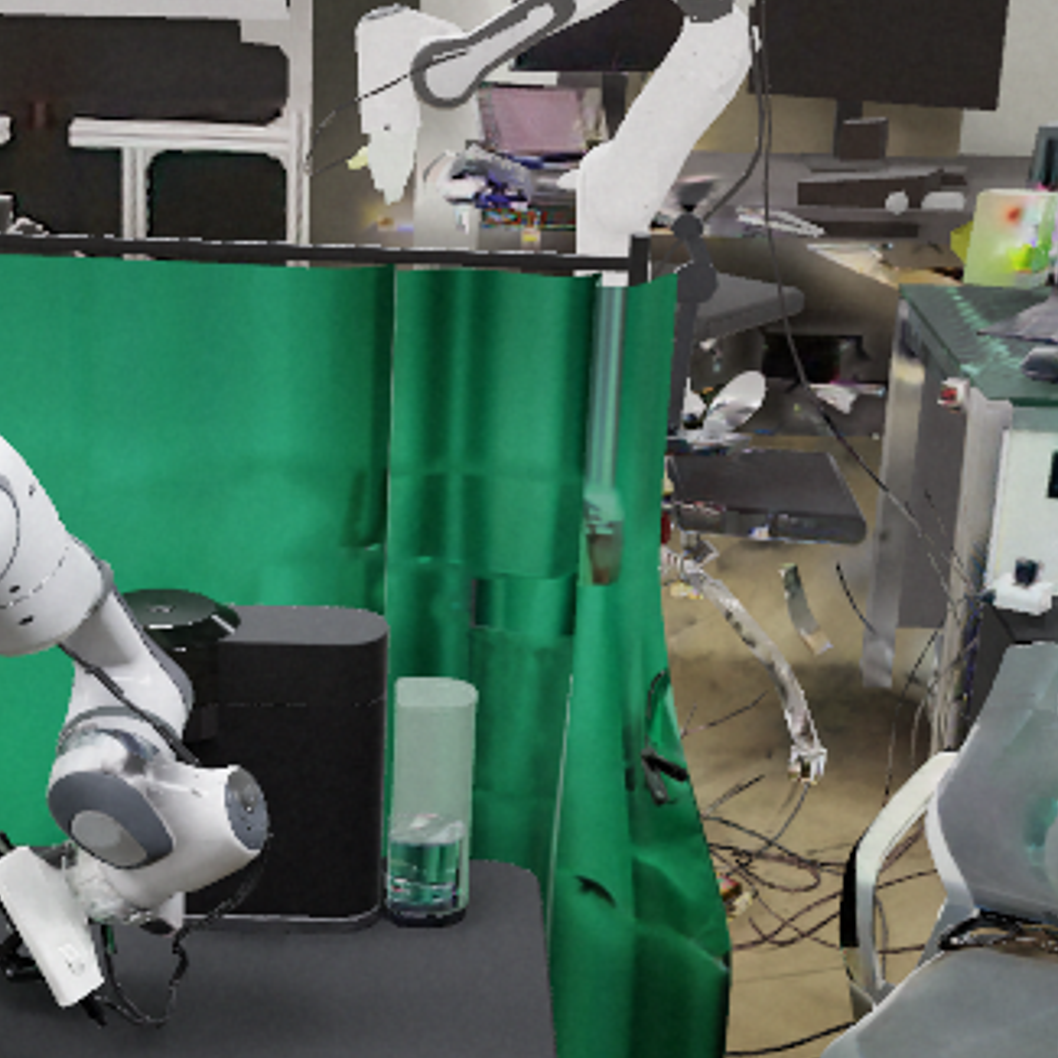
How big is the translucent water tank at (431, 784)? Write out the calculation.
Physical size ≈ 22.6 cm
Edges: (425, 914), (436, 677)
Size in pixels = √((436 − 425)² + (914 − 677)²) = 237 px
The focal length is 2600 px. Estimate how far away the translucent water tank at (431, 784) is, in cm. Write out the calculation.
Distance = focal length × physical size ÷ size in pixels = 2600 × 22.6 ÷ 237 = 247.9 cm
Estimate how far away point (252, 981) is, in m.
2.375
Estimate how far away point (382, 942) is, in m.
2.452
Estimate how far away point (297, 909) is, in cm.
245.6
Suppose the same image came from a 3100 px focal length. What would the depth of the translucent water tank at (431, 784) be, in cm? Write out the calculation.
Distance = focal length × physical size ÷ size in pixels = 3100 × 22.6 ÷ 237 = 295.6 cm
